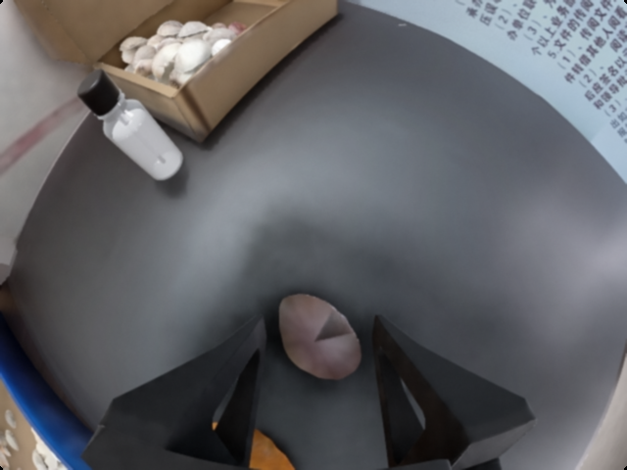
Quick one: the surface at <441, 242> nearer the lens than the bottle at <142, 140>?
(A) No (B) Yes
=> (A) No
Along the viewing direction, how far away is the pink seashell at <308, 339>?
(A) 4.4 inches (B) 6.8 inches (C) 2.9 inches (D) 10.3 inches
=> (A) 4.4 inches
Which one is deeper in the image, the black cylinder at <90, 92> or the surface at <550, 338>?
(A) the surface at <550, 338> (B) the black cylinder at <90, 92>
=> (A) the surface at <550, 338>
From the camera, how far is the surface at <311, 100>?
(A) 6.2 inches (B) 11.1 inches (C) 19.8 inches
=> (A) 6.2 inches
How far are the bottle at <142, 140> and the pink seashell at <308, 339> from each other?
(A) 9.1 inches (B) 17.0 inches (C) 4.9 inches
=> (C) 4.9 inches
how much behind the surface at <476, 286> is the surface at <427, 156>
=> 0.8 inches
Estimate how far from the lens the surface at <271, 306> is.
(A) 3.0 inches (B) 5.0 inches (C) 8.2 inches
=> (B) 5.0 inches
